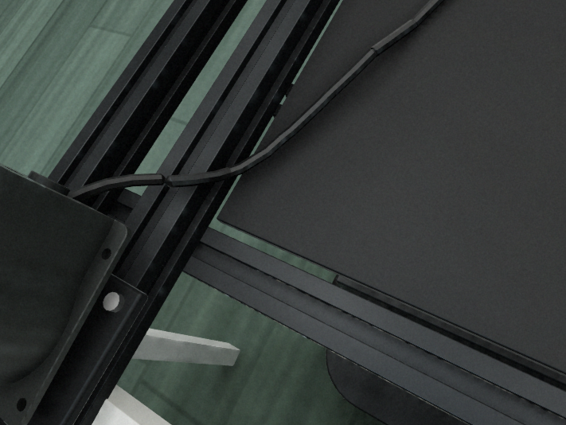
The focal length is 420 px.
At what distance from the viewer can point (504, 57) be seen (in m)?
0.235

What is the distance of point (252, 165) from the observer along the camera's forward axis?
9.33 inches

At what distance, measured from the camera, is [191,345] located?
0.777m

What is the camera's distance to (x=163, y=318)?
1073 millimetres

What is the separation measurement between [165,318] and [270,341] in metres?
0.289

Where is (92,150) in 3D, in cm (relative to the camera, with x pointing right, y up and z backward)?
(-12.1, 4.0, -26.6)

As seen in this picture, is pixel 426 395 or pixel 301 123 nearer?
pixel 426 395

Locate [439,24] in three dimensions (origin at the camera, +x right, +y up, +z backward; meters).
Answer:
(0.095, 0.114, -0.256)

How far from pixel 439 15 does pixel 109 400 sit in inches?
11.51

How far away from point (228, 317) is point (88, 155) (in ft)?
2.655

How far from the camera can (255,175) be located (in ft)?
0.815

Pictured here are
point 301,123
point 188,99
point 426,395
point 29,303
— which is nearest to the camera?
point 29,303

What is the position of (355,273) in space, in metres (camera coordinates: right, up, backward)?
(0.036, -0.030, -0.210)

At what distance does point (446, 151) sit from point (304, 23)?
121mm

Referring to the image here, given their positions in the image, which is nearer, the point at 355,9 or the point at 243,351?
the point at 355,9

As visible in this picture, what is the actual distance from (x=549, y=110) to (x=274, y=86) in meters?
0.153

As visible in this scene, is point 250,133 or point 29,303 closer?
point 29,303

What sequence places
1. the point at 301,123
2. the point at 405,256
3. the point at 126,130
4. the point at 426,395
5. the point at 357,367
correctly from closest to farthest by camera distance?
the point at 426,395 < the point at 405,256 < the point at 301,123 < the point at 126,130 < the point at 357,367

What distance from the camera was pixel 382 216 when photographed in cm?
21.8

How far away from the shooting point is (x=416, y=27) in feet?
0.844

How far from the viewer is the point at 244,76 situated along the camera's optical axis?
0.840 feet

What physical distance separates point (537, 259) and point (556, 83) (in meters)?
0.098

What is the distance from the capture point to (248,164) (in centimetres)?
23.6
